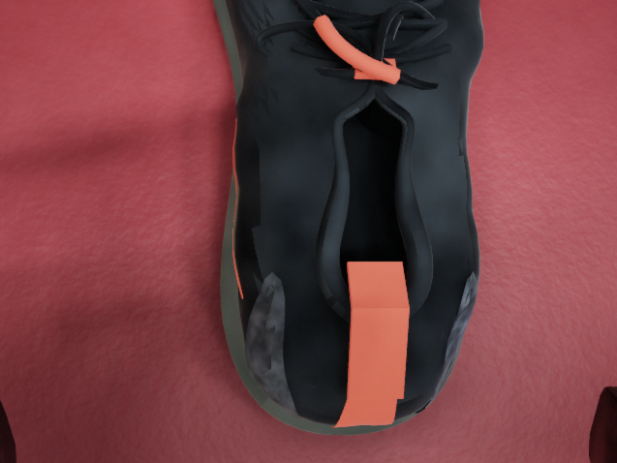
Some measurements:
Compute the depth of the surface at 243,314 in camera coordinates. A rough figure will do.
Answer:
Approximately 20 centimeters
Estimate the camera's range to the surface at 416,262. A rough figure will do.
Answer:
Approximately 18 centimeters
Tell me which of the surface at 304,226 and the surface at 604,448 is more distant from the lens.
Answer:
The surface at 304,226
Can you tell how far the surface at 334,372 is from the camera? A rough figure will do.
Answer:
Approximately 18 centimeters
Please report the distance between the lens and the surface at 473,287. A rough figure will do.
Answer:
Approximately 19 centimeters
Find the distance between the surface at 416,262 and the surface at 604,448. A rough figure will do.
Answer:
Approximately 9 centimeters
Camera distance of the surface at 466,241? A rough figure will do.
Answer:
Approximately 19 centimeters
